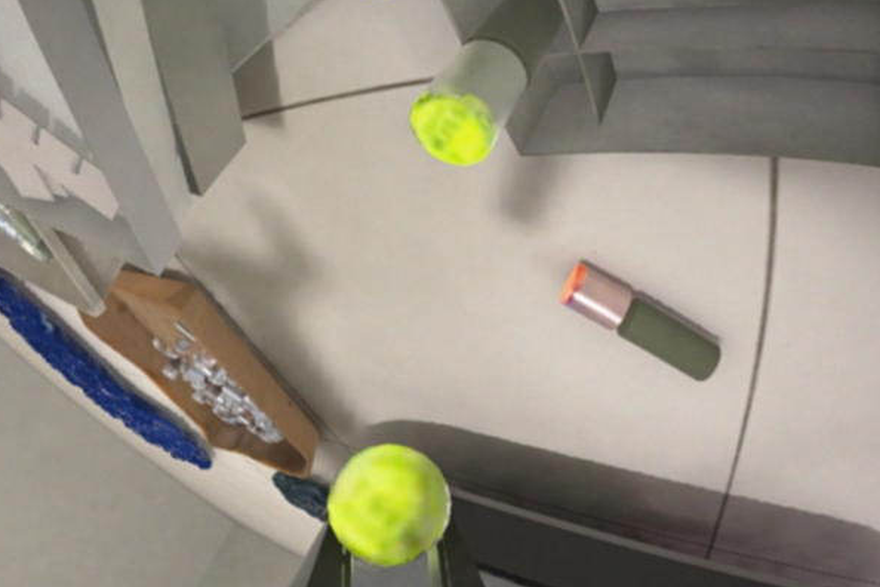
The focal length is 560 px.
Tell me the sideways offset of the card divider at pixel column 8, row 119 relative to the end effector. Use m.
Left: 0.139 m.
The card divider at pixel column 8, row 119 is how far from the camera? Use m.
0.171 m.
